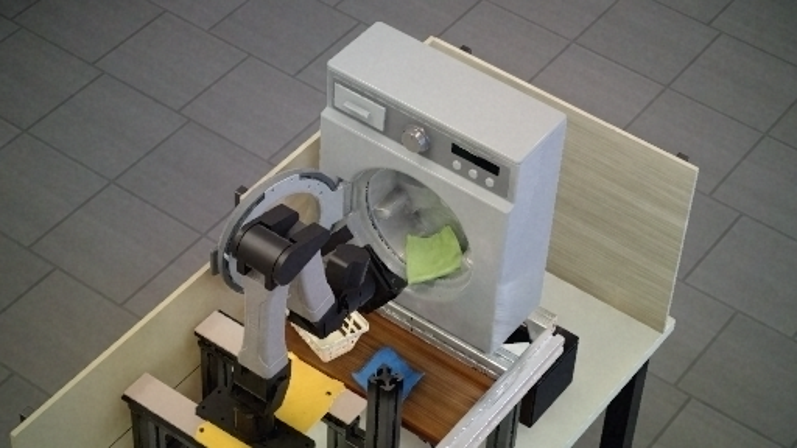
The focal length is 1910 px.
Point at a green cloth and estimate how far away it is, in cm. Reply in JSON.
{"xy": [427, 262], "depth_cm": 333.2}
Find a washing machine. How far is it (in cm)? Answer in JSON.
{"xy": [500, 153], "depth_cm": 299.0}
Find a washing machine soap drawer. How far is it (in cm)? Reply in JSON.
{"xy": [363, 111], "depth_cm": 312.1}
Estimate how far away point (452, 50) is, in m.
3.476
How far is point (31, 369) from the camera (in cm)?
441.1
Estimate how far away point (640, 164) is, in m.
3.344
